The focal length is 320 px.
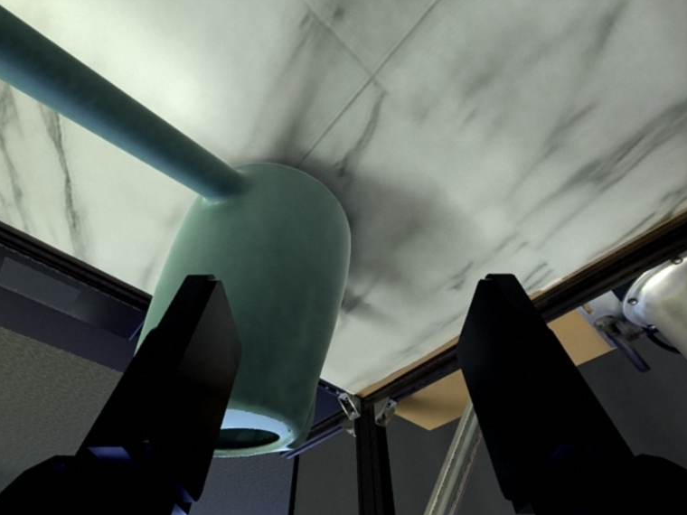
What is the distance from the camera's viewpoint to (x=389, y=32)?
8.21 inches

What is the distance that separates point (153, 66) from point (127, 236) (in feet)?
0.515

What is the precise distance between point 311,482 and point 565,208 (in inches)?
47.77

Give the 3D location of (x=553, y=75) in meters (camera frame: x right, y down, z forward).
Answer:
(0.145, -0.125, 0.224)

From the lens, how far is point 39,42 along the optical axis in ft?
0.317

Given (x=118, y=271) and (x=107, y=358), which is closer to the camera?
(x=118, y=271)

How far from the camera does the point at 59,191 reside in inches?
10.86

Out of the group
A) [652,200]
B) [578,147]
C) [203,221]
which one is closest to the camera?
[203,221]

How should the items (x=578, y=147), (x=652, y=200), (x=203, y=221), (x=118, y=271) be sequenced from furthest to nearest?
1. (x=118, y=271)
2. (x=652, y=200)
3. (x=578, y=147)
4. (x=203, y=221)

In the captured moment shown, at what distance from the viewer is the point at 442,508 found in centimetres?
31.5

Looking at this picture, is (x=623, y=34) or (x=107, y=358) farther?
(x=107, y=358)

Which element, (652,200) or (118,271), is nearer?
(652,200)

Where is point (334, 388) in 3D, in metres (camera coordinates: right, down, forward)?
(-0.012, 0.185, 0.460)

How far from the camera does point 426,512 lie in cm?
32.4

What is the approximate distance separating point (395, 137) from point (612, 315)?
32.7cm

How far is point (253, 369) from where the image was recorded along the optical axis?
0.460ft

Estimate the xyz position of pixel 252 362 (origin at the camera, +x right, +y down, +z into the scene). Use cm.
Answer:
(-4.0, 4.6, 14.2)

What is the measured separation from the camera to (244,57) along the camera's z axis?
8.52 inches

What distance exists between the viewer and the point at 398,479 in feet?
3.021

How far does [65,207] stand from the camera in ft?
0.934

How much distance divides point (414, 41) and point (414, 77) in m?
0.021

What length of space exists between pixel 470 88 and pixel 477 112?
0.059 ft

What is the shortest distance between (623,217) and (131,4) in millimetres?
411
